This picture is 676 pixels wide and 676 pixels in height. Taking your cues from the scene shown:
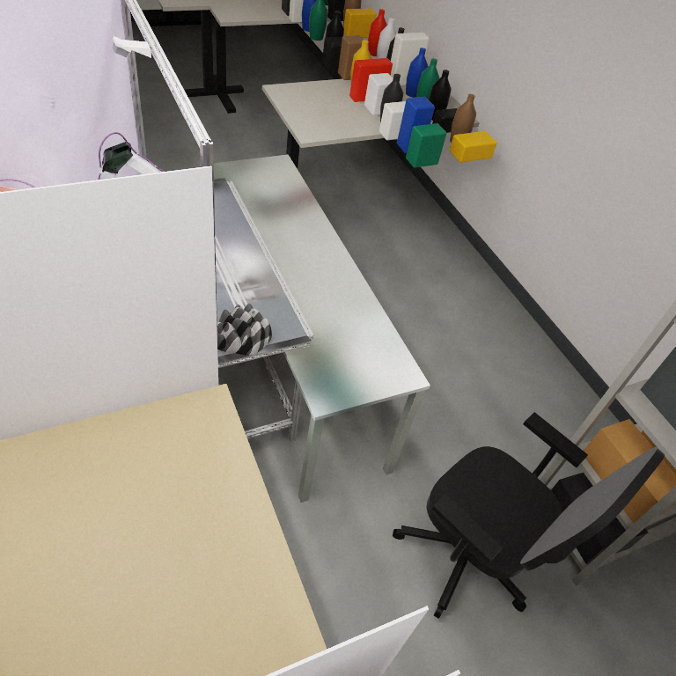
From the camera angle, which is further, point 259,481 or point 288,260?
point 288,260

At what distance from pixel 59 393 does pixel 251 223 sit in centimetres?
133.9

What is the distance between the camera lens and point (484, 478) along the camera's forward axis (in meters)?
2.54

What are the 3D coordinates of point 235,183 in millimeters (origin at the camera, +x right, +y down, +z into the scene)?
(-543, -818, 3253)

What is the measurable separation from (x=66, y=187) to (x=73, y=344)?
1.869 feet

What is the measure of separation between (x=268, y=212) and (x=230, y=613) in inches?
77.13

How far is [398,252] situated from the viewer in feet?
13.76

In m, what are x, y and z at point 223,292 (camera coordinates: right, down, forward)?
(-0.498, -0.196, 2.661)

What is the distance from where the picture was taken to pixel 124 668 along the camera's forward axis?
167.6cm

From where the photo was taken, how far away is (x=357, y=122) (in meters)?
3.79

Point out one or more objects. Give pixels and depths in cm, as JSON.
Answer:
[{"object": "checked cloth", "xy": [235, 326], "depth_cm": 243.3}]

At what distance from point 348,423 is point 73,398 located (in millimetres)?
1502

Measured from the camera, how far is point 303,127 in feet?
12.07

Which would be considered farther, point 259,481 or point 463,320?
point 463,320

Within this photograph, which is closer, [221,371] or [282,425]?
[282,425]

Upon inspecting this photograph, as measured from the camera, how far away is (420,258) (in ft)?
13.71

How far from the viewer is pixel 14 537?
187.0 cm

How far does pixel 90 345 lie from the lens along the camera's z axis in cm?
192.3
